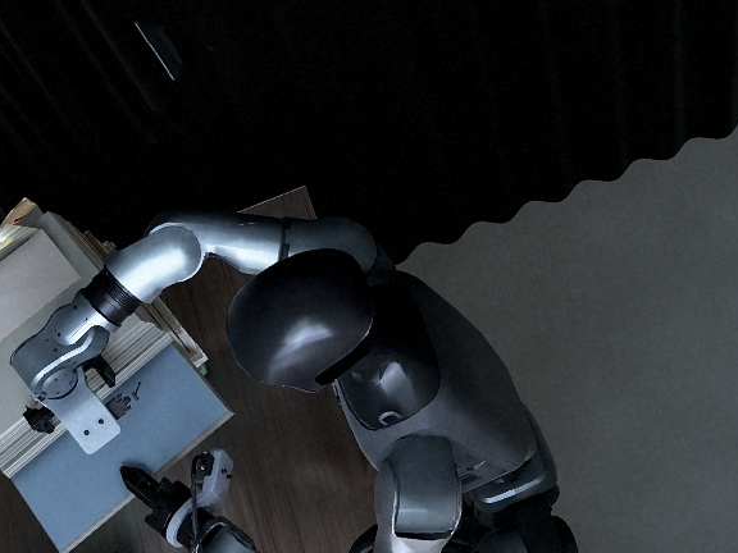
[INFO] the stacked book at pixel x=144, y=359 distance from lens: 1.49 m
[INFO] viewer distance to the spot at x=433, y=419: 1.19 m
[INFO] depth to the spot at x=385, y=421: 1.19 m
